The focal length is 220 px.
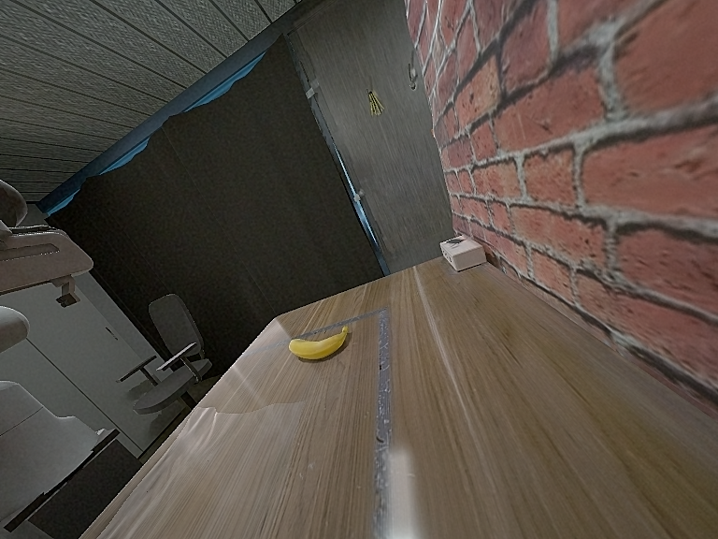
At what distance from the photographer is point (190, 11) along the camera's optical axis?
1.197 m

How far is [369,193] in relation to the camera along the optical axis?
1785mm

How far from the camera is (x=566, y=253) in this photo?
0.899 ft

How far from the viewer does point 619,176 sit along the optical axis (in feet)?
0.588

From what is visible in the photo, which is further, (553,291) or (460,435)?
(553,291)

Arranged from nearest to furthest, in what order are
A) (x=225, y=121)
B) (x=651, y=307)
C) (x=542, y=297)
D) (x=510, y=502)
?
(x=510, y=502) → (x=651, y=307) → (x=542, y=297) → (x=225, y=121)

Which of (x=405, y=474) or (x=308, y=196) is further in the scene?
(x=308, y=196)

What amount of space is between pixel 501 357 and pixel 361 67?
1.963 metres

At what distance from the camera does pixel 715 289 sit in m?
0.144

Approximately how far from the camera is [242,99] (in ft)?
5.216

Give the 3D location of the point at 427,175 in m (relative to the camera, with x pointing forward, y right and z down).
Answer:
(1.695, 0.535, -0.732)

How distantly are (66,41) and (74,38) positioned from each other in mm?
38

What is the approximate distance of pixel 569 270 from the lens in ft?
0.897

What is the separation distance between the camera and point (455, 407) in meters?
0.252

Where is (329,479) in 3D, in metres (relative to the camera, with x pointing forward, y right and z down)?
(0.240, -0.032, 0.231)

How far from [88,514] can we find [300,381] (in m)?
0.543

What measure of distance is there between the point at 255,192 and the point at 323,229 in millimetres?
641
